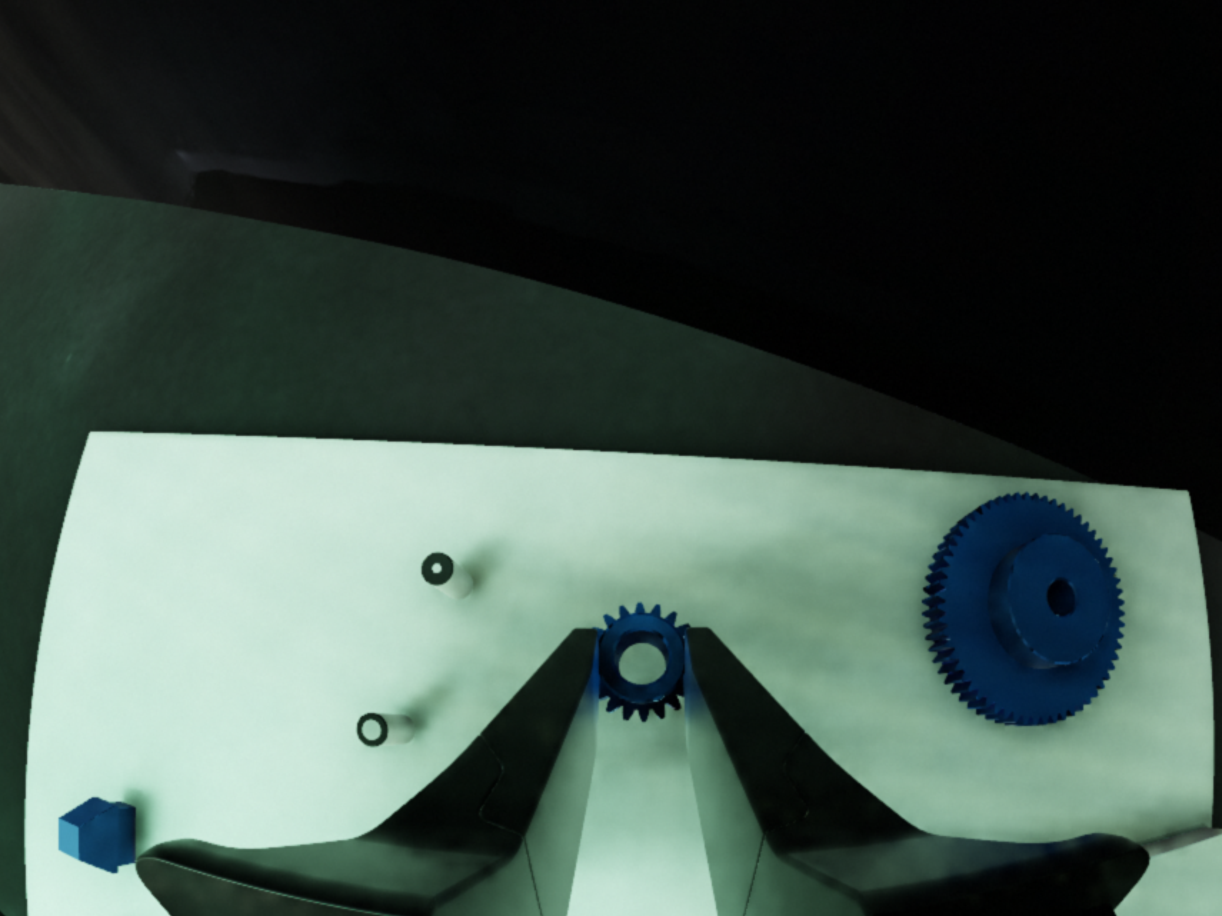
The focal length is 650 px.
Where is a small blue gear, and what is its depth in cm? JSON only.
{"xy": [611, 685], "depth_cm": 10.6}
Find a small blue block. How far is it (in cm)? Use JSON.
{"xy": [109, 822], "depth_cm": 12.0}
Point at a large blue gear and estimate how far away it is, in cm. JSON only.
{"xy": [1031, 636], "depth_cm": 13.2}
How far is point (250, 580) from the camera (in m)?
0.158
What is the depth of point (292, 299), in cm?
19.8
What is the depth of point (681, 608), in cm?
15.7
